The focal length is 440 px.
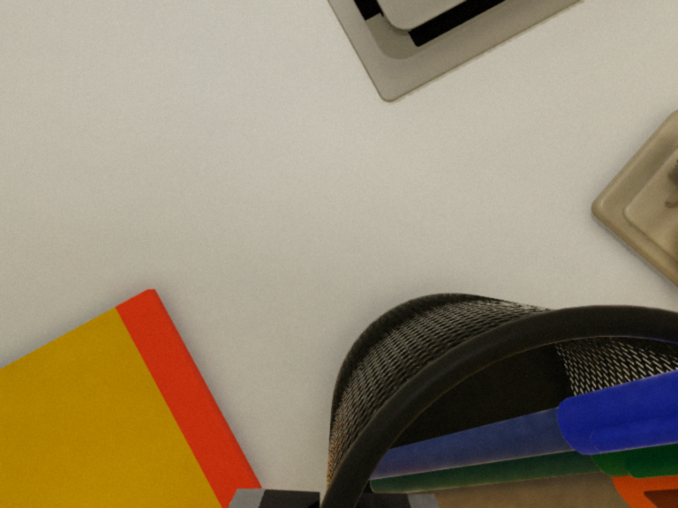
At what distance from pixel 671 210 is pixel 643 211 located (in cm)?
1.0

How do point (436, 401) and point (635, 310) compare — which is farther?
point (436, 401)

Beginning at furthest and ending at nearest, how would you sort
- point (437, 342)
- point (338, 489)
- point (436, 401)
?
point (436, 401) > point (437, 342) > point (338, 489)

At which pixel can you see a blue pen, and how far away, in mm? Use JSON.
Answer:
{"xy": [648, 418], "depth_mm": 65}

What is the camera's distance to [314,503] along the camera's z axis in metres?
0.072

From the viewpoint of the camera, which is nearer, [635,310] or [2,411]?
[635,310]

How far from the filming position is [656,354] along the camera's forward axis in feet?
0.295

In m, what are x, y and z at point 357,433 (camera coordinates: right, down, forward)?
(0.003, 0.031, 0.076)

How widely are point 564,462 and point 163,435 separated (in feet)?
0.449

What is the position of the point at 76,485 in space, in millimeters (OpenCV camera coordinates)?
(-98, 86, 162)

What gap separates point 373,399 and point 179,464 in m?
0.117

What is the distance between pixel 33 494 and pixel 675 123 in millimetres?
276

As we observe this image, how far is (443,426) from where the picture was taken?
0.503 ft

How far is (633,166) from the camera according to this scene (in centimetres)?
16.2

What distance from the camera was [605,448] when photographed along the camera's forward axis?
70mm

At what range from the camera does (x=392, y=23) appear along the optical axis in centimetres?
17.0

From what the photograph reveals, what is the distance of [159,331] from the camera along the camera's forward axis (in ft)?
0.537

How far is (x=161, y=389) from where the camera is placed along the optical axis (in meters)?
0.163
